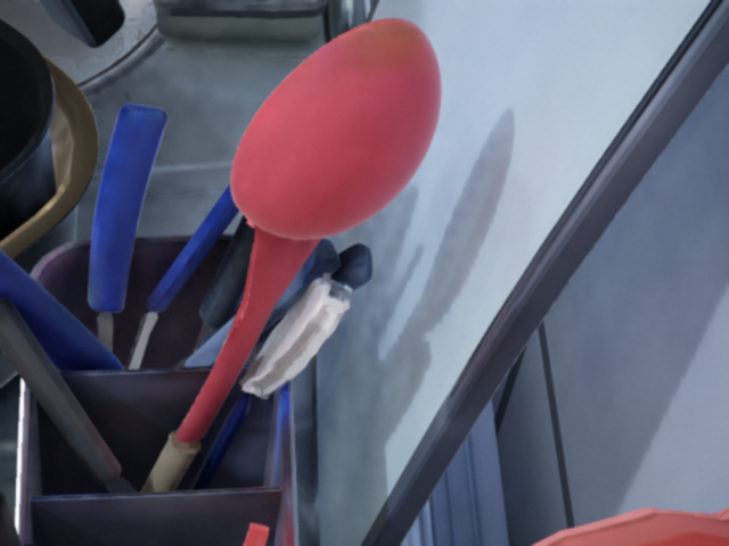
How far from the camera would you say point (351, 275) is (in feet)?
1.629

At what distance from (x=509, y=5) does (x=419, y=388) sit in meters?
0.120

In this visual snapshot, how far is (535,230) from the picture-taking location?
17.60 inches

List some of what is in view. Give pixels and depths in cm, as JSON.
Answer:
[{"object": "dark grey handled utensil", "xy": [21, 352], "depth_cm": 49.4}, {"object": "blue handled utensil", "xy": [202, 236], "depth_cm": 53.3}, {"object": "red serving spoon", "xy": [347, 149], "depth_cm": 43.8}]

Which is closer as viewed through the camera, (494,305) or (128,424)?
(494,305)

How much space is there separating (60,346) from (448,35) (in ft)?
0.534

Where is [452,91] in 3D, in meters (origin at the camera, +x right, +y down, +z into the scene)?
(0.028, -0.058, 0.543)

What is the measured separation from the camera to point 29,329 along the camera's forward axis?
1.621 ft

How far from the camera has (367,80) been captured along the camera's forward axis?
431 mm

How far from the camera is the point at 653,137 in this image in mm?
398

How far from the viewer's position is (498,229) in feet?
1.563

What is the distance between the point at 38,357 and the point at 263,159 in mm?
103

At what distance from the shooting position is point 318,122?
0.432 metres

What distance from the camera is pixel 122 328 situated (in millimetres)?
577

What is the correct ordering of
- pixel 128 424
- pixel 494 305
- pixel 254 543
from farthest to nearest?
pixel 128 424
pixel 494 305
pixel 254 543

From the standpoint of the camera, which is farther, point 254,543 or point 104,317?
point 104,317

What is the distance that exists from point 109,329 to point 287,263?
88mm

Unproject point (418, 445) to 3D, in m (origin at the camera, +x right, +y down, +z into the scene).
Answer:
(0.016, 0.052, 0.516)
